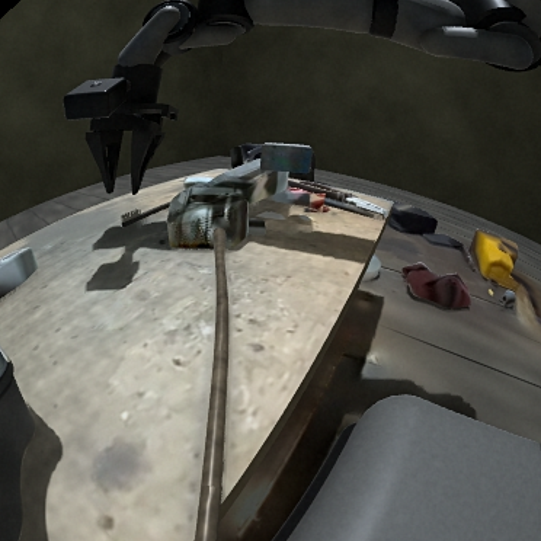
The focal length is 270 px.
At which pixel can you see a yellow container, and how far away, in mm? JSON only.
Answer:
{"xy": [486, 252], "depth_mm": 769}

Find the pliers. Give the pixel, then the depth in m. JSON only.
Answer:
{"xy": [371, 207], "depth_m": 0.387}

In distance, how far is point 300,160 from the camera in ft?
0.983

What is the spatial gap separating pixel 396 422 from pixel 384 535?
0.263ft

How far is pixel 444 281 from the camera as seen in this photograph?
60.1cm

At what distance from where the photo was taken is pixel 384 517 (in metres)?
0.089

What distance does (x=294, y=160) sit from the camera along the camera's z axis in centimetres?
30.0

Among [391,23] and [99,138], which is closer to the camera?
[391,23]

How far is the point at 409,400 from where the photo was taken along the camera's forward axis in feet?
0.532

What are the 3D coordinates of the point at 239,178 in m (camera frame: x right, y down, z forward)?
(-0.038, -0.110, 0.306)

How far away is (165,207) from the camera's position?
36.5cm

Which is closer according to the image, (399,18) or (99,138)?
(399,18)

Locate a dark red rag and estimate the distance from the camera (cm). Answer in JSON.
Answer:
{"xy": [451, 288], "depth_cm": 57.7}

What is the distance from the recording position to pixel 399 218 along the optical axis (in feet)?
3.358

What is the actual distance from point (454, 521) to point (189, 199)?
349mm

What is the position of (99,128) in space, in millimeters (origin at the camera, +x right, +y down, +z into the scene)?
(-172, -145, 207)

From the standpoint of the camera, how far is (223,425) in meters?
0.103

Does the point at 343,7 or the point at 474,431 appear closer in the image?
the point at 474,431

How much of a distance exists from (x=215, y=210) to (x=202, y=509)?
0.231 metres

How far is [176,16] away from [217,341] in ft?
0.952

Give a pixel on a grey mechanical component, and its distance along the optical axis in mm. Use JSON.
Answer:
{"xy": [192, 213], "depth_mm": 251}
